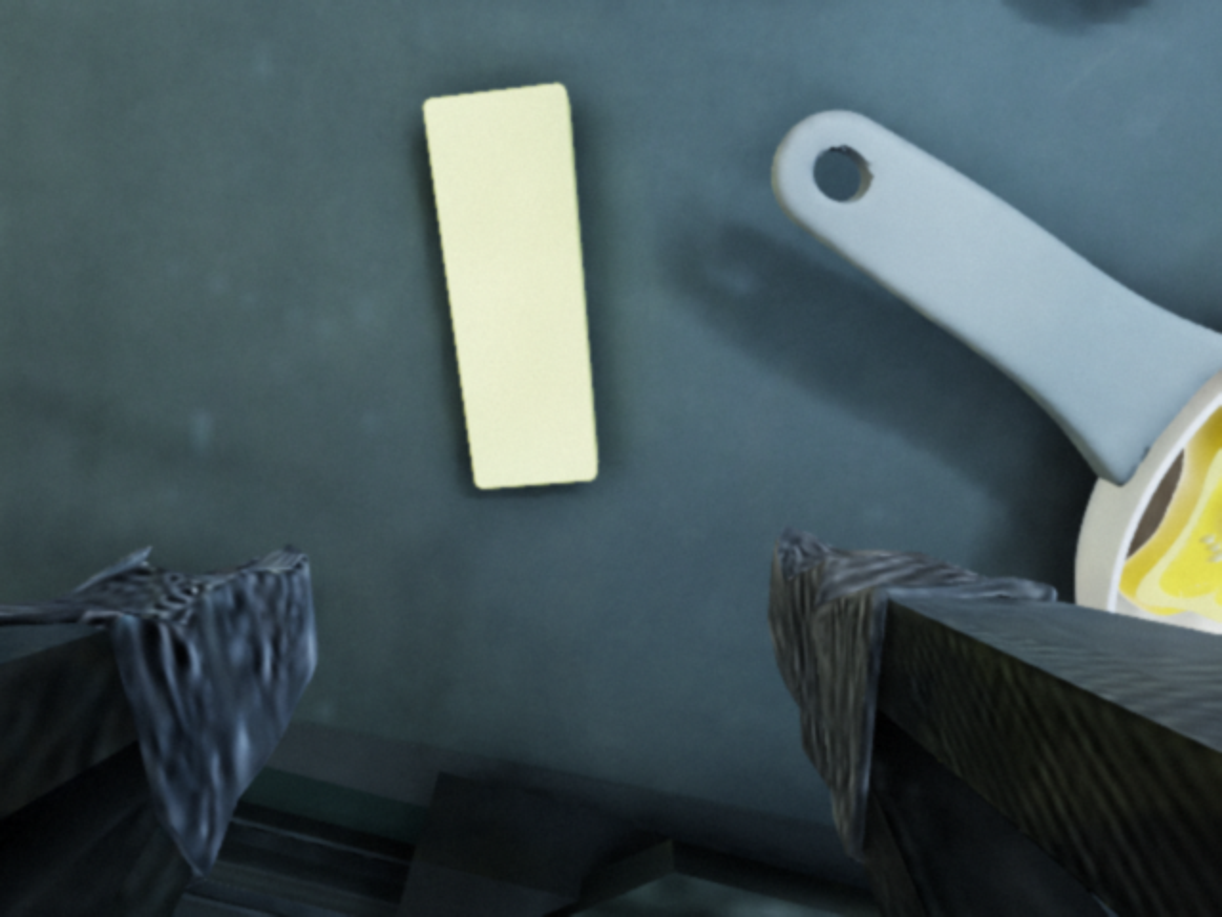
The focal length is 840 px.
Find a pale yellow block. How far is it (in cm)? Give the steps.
Position in the image: (512, 421)
Opposite edges: (494, 89), (541, 483)
Apparent size = √((541 - 494)² + (483 - 89)²) = 397 px
True size ≈ 7.6 cm
Distance = focal length · true size / apparent size = 840 · 7.6 / 397 = 16.1 cm
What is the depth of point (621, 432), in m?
0.18
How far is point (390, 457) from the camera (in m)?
0.18
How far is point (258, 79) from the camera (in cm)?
16.3
